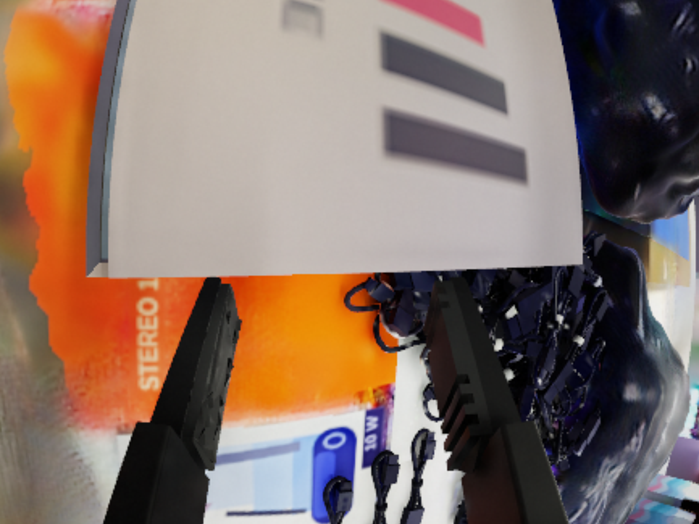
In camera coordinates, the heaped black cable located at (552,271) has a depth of 24 cm.
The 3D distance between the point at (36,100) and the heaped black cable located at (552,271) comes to 30 cm.
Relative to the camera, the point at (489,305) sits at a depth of 25 cm.
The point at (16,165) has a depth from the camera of 13 cm.
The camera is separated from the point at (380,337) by 23 cm.
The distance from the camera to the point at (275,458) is 20 cm.
